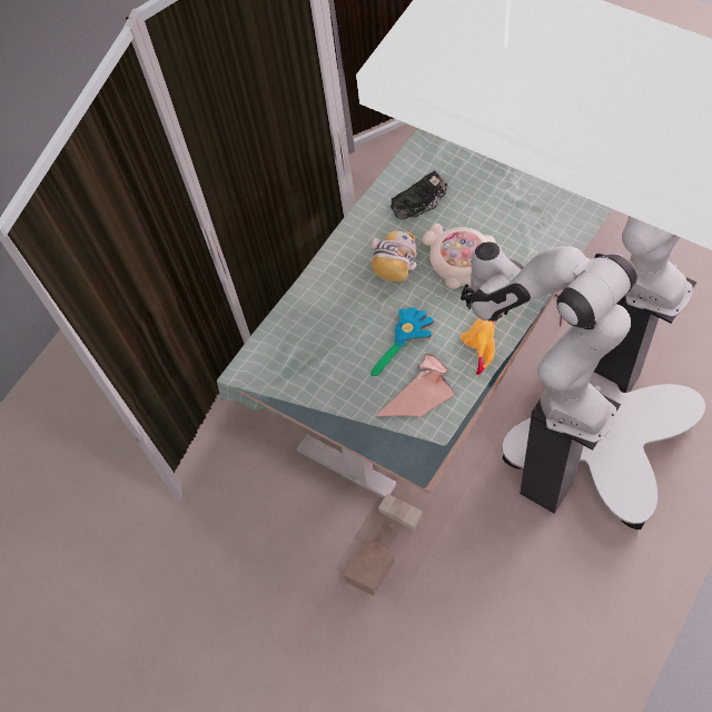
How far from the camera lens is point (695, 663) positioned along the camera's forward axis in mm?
3493

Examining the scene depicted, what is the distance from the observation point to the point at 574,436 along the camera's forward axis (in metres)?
3.14

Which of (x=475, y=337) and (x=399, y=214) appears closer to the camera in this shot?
(x=475, y=337)

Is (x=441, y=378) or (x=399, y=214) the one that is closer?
(x=441, y=378)

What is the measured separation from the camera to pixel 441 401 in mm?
3233

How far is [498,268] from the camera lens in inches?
115.30

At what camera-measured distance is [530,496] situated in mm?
3777

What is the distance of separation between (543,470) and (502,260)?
888 millimetres

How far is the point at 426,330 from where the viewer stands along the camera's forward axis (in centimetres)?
333.7

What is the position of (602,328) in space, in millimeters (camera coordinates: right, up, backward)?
(605, 67, -2622)

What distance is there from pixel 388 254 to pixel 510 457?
880 millimetres

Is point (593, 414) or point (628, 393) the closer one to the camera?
point (593, 414)

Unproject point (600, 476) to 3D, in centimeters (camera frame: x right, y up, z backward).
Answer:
(84.2, -41.6, -367.9)

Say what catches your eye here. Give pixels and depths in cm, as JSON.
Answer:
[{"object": "pink cloth", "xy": [416, 398], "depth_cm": 323.1}, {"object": "blue hand clapper", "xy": [404, 329], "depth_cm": 334.6}, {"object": "orange rubber chicken", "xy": [485, 332], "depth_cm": 327.2}, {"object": "plush toy", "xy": [388, 263], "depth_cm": 337.7}]

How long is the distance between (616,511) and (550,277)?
1.27 meters

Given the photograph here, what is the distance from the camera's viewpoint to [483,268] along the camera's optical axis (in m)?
2.95

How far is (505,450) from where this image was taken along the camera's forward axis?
3.75 m

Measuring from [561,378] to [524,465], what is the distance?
0.81 meters
